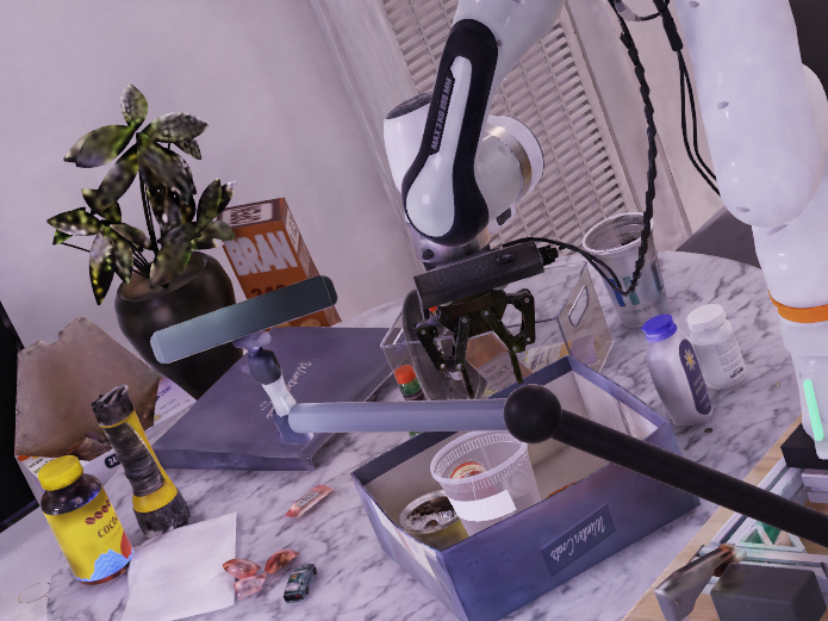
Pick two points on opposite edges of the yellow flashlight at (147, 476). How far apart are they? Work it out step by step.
True span ≈ 20.0 cm
Edges: (112, 388), (169, 531)
Span in the image = √((169 - 112)² + (531 - 388)²) = 154 px
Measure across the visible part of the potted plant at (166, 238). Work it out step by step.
True span ≈ 27.2 cm
Edges: (95, 297), (236, 181)
Span in the image = √((236 - 95)² + (297 - 181)²) = 183 px
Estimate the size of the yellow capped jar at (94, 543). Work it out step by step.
True span ≈ 13.8 cm
Edges: (66, 486), (112, 579)
Span in the image = √((112 - 66)² + (579 - 486)²) = 104 px
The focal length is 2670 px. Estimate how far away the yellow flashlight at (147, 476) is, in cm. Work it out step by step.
Distance = focal length × true span / span in the image = 2670 × 20.0 / 154 = 346.8 cm
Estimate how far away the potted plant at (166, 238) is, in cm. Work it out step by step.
Distance = focal length × true span / span in the image = 2670 × 27.2 / 183 = 396.9 cm
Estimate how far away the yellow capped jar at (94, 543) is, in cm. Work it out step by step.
Distance = focal length × true span / span in the image = 2670 × 13.8 / 104 = 354.3 cm
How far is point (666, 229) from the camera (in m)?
4.93
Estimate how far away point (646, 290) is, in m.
3.48
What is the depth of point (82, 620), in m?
3.35
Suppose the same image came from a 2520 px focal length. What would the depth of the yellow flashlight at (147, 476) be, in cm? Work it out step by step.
Distance = focal length × true span / span in the image = 2520 × 20.0 / 154 = 327.3 cm
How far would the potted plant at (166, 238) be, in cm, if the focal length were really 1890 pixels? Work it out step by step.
Distance = focal length × true span / span in the image = 1890 × 27.2 / 183 = 280.9 cm
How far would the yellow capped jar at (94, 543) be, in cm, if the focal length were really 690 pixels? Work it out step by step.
Distance = focal length × true span / span in the image = 690 × 13.8 / 104 = 91.6 cm
